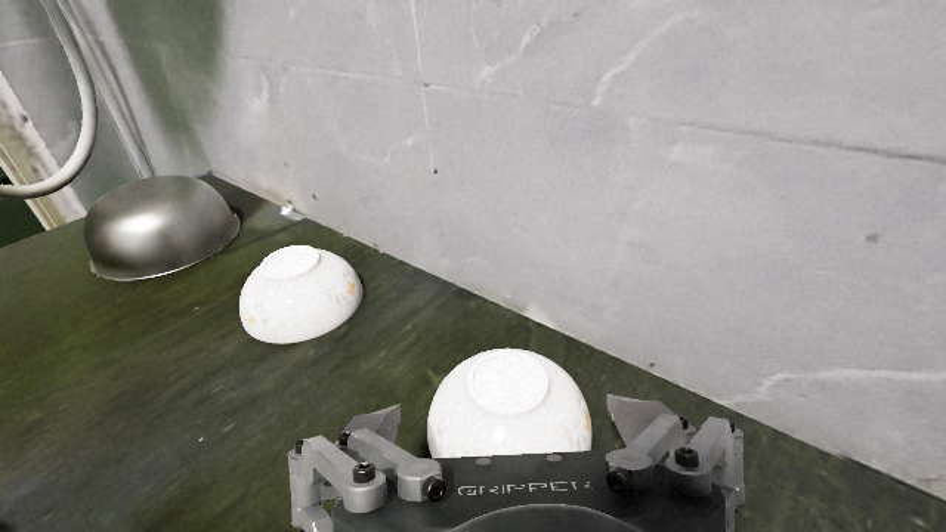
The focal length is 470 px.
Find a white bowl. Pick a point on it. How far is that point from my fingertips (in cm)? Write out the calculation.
Where the fingertips would meet: at (501, 397), depth: about 22.8 cm
White bowl: at (283, 308), depth: about 30.9 cm
Ahead = object depth - fingertip depth = 30.9 - 22.8 = 8.1 cm
Right of the fingertips: about -13.9 cm
Down from the fingertips: about -3.6 cm
Total distance = sqrt(ahead^2 + right^2 + down^2) = sqrt(8.1^2 + (-13.9)^2 + (-3.6)^2) = 16.5 cm
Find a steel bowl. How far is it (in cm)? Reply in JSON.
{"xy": [160, 241], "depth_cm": 38.2}
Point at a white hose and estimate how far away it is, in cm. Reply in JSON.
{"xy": [49, 183], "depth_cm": 58.3}
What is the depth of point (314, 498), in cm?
14.5
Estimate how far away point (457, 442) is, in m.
0.220
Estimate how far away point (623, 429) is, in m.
0.193
